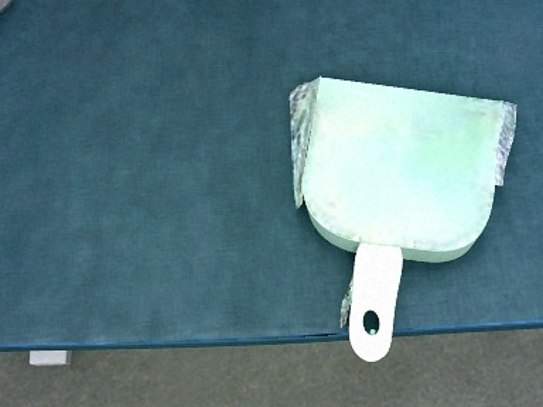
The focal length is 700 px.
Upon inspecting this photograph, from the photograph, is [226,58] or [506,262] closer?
[506,262]

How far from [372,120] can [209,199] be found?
0.427ft

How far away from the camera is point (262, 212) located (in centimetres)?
50.6

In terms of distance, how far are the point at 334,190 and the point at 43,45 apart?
278 millimetres

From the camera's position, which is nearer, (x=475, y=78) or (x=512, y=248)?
(x=512, y=248)

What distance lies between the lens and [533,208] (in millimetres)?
484

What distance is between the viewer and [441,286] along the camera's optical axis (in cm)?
47.5

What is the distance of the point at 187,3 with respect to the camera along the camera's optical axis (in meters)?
0.568

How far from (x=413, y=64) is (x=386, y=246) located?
15.5 centimetres

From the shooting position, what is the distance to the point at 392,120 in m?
0.494

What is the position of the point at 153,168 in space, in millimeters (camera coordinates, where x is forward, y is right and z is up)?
(526, -89, 26)

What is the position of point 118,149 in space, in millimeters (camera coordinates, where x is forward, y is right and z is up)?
(535, -117, 41)

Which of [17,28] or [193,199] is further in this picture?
[17,28]

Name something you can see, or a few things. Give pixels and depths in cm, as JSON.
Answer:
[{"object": "dustpan", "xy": [420, 177], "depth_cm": 46.6}]

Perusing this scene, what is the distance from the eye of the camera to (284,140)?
52.1cm

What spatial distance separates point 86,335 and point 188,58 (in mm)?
225

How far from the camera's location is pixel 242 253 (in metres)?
0.498

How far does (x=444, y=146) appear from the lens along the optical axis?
0.479 m
